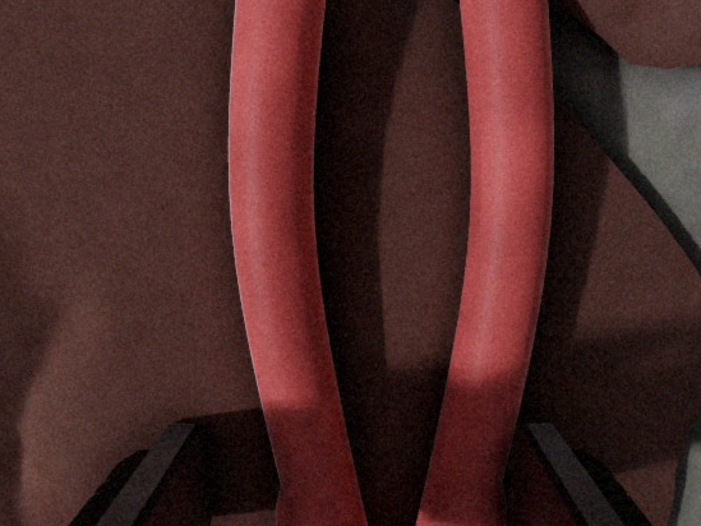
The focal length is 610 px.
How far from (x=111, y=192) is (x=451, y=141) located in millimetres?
63

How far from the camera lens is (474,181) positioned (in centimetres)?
10.6

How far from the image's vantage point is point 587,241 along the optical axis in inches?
4.62

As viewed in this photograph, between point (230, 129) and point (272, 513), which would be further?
point (272, 513)

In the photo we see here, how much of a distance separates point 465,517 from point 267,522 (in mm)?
41

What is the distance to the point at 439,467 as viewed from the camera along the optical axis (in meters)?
0.113

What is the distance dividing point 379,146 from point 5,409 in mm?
87

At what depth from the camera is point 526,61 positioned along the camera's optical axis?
96mm

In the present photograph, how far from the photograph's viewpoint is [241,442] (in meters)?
0.119

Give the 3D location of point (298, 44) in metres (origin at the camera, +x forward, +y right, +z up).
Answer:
(0.095, -0.008, 0.034)

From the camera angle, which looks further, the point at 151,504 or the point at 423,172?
the point at 423,172

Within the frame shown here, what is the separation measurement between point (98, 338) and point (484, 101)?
81 millimetres

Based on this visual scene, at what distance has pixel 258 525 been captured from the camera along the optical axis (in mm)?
125

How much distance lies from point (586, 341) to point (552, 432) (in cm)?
2.0

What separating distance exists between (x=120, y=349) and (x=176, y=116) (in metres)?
0.044

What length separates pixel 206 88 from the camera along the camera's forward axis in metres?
0.110

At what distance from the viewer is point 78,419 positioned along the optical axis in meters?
0.117

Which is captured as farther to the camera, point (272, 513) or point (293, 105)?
point (272, 513)

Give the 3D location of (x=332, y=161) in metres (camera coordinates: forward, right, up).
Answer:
(0.112, -0.003, 0.019)

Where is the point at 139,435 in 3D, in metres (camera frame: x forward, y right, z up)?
(0.118, -0.040, -0.033)

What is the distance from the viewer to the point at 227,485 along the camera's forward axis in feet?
0.397
